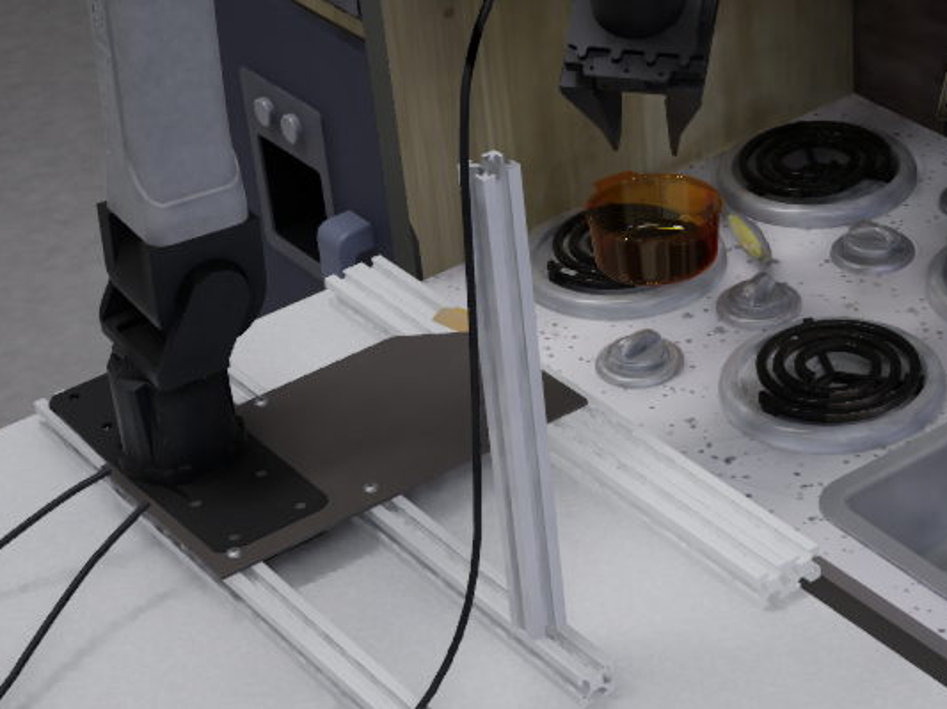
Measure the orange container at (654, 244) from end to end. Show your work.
Real span ~ 8.1 cm
Edge pixels: (590, 225), (719, 233)
Span in pixels = sqrt((719 - 590)**2 + (233 - 225)**2) = 129 px
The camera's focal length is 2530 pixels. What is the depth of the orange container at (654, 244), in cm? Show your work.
Depth = focal length * real span / span in pixels = 2530 * 8.1 / 129 = 158.9 cm
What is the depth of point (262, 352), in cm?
148.8
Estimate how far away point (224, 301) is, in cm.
129.1
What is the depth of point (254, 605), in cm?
125.4
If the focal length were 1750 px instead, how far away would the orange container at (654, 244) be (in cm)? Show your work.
Depth = focal length * real span / span in pixels = 1750 * 8.1 / 129 = 109.9 cm
